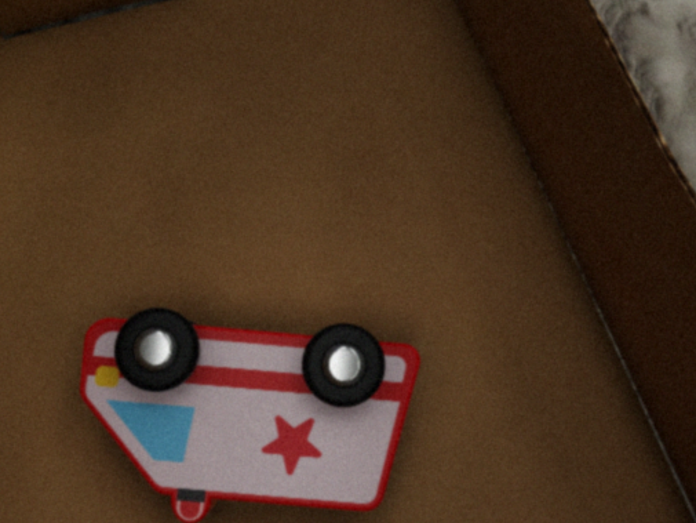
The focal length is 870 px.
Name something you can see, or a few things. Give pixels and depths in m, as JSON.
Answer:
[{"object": "red toy car", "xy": [240, 425], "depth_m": 0.174}]

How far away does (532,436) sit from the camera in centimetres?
19.9

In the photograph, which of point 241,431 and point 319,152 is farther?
point 319,152

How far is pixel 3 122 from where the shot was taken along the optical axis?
22.1cm

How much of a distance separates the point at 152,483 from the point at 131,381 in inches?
0.82

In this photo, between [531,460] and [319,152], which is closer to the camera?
[531,460]

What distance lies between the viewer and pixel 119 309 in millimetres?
204

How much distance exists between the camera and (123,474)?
191 mm

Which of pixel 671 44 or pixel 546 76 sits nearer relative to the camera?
pixel 546 76

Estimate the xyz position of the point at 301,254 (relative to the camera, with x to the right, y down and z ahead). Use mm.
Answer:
(-11, -2, 212)

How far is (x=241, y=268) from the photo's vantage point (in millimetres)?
210

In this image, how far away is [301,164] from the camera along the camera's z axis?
22.1 cm

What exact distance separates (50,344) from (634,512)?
13.7 cm

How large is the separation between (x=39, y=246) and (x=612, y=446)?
0.142 meters

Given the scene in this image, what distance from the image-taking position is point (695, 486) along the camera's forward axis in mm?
189

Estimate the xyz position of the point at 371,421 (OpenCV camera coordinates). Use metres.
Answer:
(0.005, 0.032, 0.175)

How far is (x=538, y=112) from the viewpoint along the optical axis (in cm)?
20.9

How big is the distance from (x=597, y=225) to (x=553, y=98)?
0.099 feet
